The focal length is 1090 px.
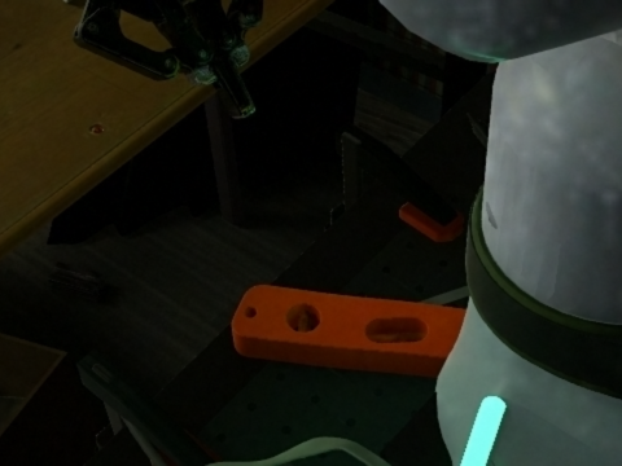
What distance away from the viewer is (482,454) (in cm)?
50.1

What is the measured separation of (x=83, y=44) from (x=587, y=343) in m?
0.337

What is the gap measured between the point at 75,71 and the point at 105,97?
0.132ft

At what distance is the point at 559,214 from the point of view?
397 millimetres

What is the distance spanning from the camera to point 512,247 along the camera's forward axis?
43.1cm

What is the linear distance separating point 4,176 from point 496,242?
39.5cm

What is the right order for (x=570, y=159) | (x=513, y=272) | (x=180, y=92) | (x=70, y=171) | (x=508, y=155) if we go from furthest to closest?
(x=180, y=92)
(x=70, y=171)
(x=513, y=272)
(x=508, y=155)
(x=570, y=159)

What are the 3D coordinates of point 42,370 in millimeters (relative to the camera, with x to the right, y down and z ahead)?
(-355, 182, 1443)

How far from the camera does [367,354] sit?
61.4cm

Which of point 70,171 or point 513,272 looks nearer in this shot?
point 513,272

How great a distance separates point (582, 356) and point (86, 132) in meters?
0.425

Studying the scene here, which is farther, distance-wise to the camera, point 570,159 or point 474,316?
point 474,316

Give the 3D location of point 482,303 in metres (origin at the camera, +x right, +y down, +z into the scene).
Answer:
(0.074, 0.030, 0.465)

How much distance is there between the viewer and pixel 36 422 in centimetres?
137.4

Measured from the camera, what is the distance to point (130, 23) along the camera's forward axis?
0.831m

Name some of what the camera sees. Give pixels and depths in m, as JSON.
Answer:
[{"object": "orange spirit level", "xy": [345, 329], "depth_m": 0.623}]

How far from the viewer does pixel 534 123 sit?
38.9 centimetres

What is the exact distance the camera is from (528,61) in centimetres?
40.0
